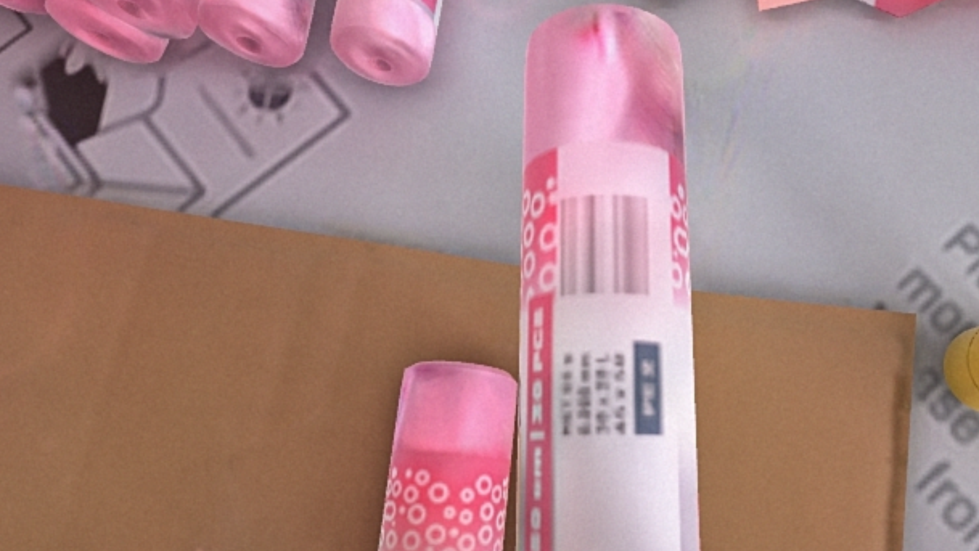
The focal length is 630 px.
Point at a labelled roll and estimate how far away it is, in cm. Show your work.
Location: (579, 428)
Opposite edges: (519, 391), (694, 391)
Size in the image = 694 - 519 = 175 px
Real size ~ 2.8 cm
Distance = focal length * real size / size in the image = 630 * 2.8 / 175 = 10.1 cm
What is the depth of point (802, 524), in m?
0.17
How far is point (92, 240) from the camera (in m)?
0.18
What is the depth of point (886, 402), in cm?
17.3
